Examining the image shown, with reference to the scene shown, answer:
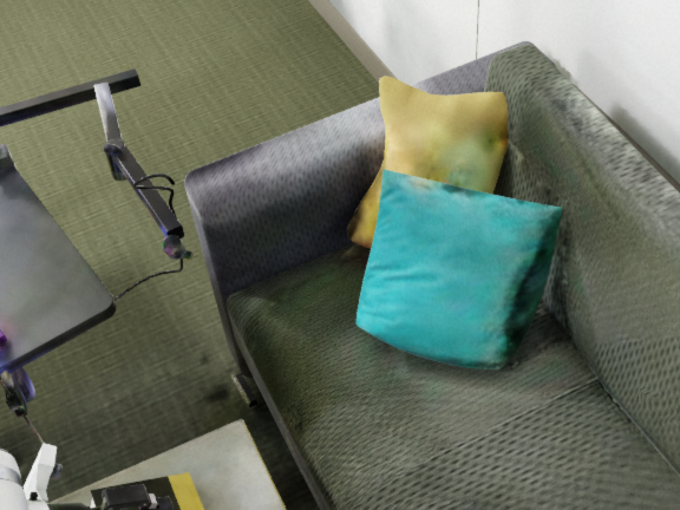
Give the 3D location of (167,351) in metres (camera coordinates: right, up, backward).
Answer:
(-0.417, -0.232, -2.283)

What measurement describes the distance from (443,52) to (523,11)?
1.494ft

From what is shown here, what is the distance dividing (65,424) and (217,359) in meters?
0.374

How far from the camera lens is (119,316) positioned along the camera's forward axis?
236.5 cm

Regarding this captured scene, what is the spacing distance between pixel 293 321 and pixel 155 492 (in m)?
0.437

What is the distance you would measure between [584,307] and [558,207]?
17.9 centimetres

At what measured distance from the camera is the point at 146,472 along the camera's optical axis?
1.560m

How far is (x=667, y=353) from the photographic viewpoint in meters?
1.452

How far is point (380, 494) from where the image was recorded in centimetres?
153.7

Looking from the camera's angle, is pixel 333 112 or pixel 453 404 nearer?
pixel 453 404

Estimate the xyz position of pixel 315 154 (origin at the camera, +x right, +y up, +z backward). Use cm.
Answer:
(-4.5, 18.9, -177.0)

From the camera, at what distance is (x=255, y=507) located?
1504mm

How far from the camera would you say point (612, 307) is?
5.099 ft

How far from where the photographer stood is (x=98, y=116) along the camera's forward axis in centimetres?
290.3

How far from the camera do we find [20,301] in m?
1.442

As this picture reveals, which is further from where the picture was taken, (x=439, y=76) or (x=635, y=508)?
(x=439, y=76)

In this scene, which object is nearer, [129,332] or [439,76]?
[439,76]
